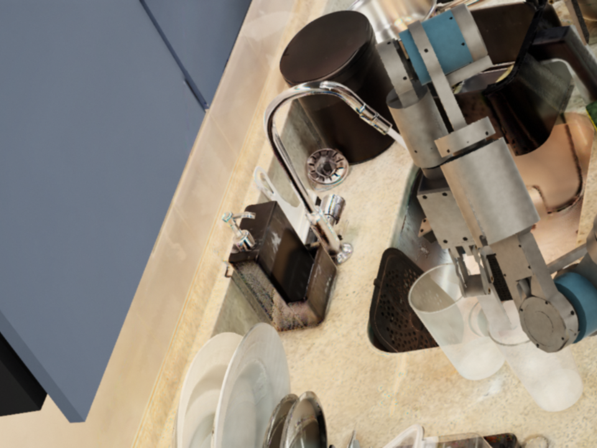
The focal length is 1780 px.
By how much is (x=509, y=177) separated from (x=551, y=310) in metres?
0.144

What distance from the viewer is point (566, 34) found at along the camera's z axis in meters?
2.472

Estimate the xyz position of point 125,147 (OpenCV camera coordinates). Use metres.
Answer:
(-0.162, -0.071, 1.670)

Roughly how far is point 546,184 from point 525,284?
2.743 ft

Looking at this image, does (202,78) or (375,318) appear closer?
(202,78)

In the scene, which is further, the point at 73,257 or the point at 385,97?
the point at 385,97

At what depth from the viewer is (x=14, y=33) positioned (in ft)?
5.048

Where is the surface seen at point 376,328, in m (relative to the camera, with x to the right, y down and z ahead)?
(0.105, 0.142, 2.401)

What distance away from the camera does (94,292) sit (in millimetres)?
1584

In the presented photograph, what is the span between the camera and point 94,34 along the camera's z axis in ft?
5.428

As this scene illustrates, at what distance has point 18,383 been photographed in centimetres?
152.1

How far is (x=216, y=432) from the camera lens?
77.51 inches

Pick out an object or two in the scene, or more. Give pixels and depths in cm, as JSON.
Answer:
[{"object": "black perforated tray", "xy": [390, 257], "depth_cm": 249.6}, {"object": "dark rectangular container", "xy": [282, 256], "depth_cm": 243.6}]

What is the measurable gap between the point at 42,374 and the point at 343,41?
1.222 metres

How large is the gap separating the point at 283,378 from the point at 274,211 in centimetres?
31.9

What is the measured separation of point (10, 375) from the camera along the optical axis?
1515 millimetres

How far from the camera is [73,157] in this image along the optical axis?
62.58 inches

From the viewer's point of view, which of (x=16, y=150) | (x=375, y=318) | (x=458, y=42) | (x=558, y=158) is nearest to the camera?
(x=16, y=150)
